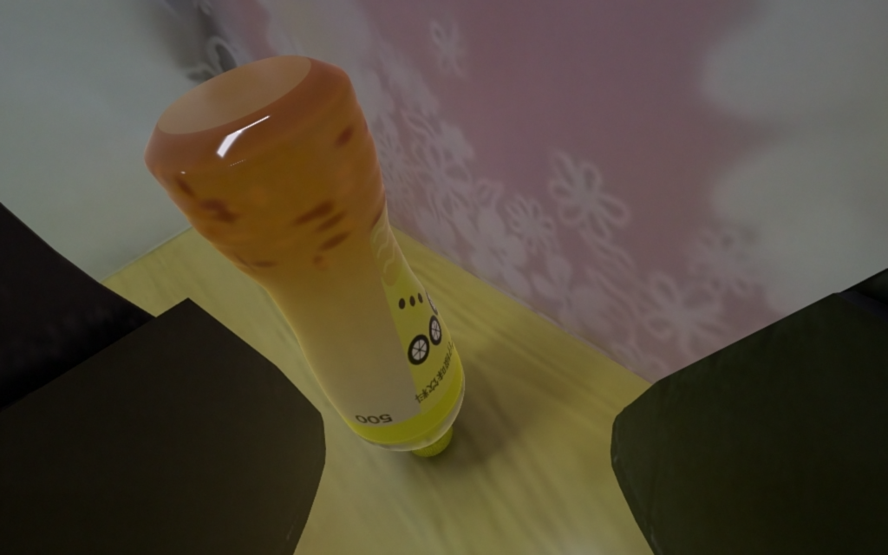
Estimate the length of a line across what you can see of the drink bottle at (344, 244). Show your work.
Actual span ~ 17.0 cm
Edges: (213, 78), (463, 396)
Apparent span = sqrt((463 - 213)**2 + (396 - 78)**2) = 405 px
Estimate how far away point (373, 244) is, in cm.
16.6
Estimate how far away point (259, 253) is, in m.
0.145
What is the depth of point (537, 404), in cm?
29.0
